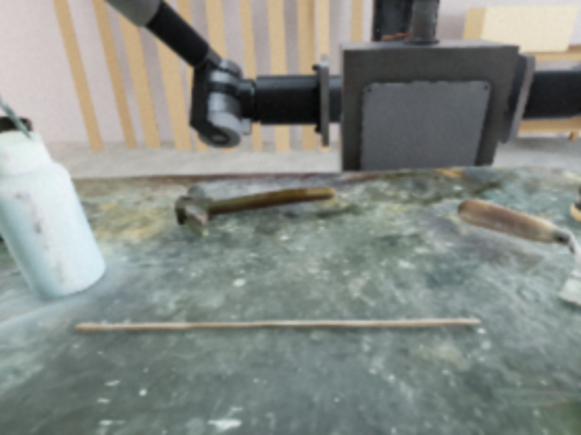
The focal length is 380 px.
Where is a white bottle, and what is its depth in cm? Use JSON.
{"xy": [46, 205], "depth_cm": 33.3}
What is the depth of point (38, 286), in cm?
36.6
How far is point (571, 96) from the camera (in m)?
0.719
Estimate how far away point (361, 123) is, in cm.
70.6
